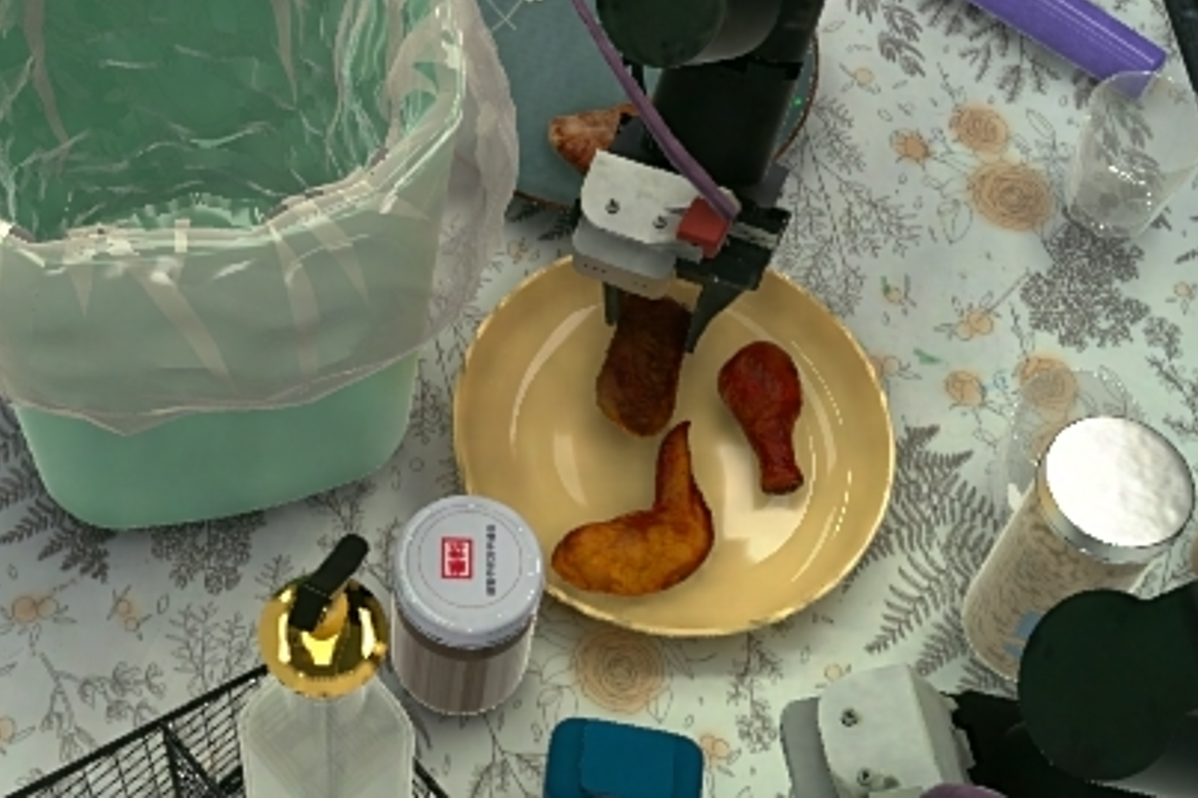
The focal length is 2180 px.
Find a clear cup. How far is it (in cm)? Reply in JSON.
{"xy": [1116, 179], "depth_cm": 103.5}
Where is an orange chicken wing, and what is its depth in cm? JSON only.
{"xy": [621, 568], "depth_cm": 95.7}
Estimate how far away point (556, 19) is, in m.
1.151
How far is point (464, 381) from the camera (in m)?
1.006
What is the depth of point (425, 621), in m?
0.871
